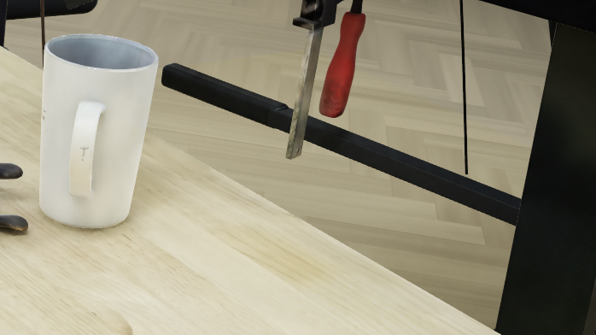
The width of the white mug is 7.6 cm.
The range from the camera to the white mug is 97.4 cm.
